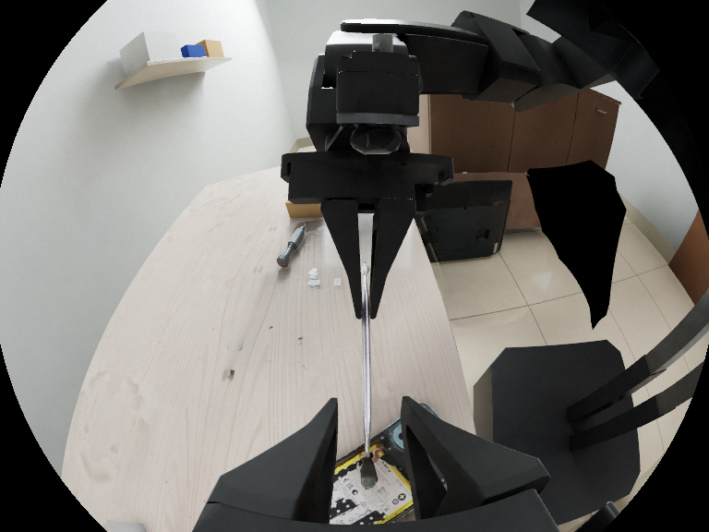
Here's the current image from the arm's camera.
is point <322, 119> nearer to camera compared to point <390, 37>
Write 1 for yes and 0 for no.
0
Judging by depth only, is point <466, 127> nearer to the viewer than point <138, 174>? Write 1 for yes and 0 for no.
0
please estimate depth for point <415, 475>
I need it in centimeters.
That's 7.3 centimetres.
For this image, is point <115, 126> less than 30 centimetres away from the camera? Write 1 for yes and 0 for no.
0
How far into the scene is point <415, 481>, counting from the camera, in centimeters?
7.1 centimetres from the camera.
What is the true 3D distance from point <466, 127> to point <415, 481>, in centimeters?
Just about 132.2 centimetres.
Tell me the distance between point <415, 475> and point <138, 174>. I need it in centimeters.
About 117.2 centimetres.
